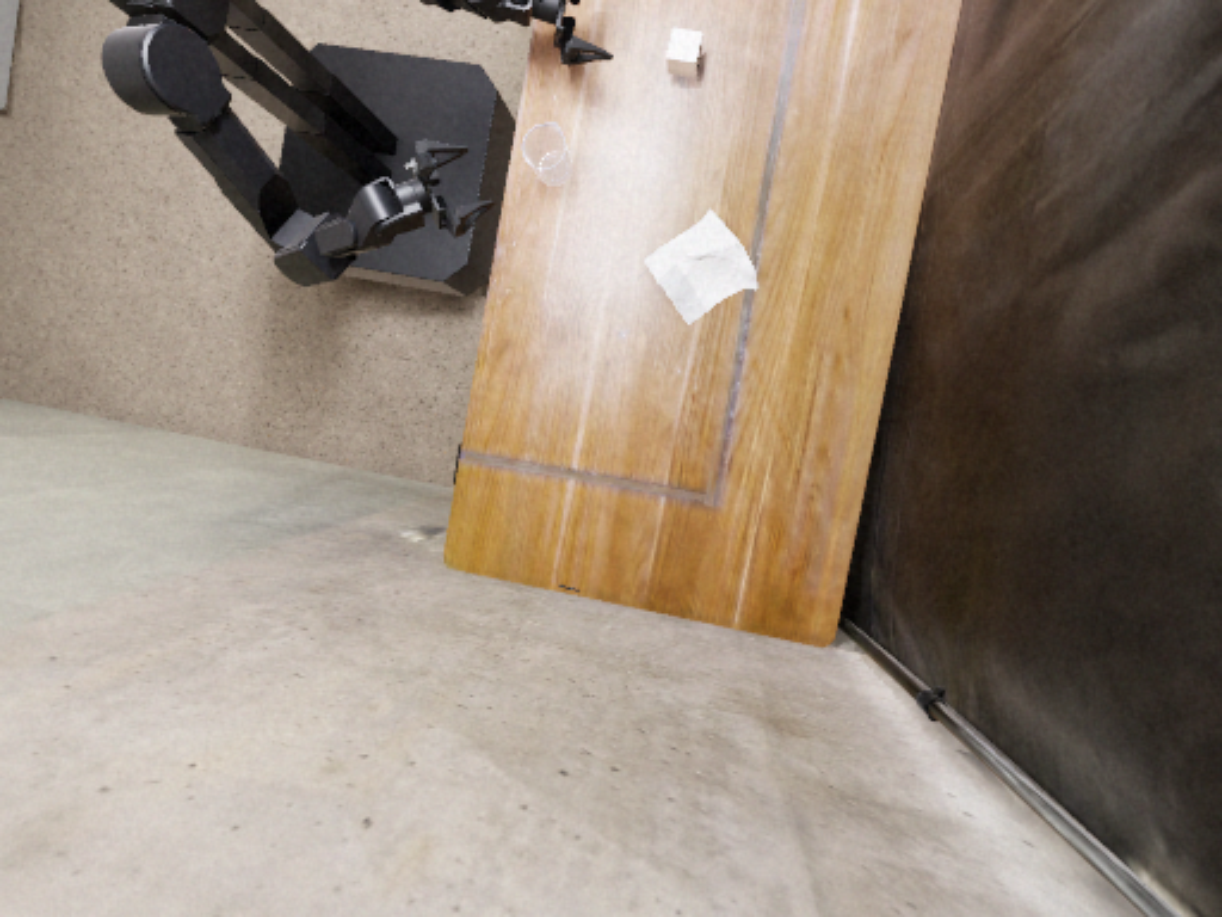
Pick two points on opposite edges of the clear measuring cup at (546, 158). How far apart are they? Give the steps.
Real size ≈ 10.7 cm
Opposite edges: (537, 124), (555, 186)
Size in the image = sqrt((555 - 537)^2 + (186 - 124)^2) = 65 px
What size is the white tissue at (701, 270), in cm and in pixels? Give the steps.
Real size ≈ 15.2 cm
Opposite edges: (668, 294), (740, 243)
Size in the image = sqrt((740 - 668)^2 + (294 - 243)^2) = 88 px
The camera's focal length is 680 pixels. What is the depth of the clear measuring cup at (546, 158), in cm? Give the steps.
Distance = focal length * real size / size in the image = 680 * 10.7 / 65 = 111.9 cm
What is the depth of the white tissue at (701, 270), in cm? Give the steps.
Distance = focal length * real size / size in the image = 680 * 15.2 / 88 = 117.5 cm
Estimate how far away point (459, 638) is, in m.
0.971
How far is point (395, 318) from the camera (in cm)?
220.5
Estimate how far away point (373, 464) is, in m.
2.232
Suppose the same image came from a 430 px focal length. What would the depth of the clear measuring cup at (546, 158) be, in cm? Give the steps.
Distance = focal length * real size / size in the image = 430 * 10.7 / 65 = 70.8 cm
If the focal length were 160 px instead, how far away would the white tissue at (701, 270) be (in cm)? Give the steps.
Distance = focal length * real size / size in the image = 160 * 15.2 / 88 = 27.6 cm
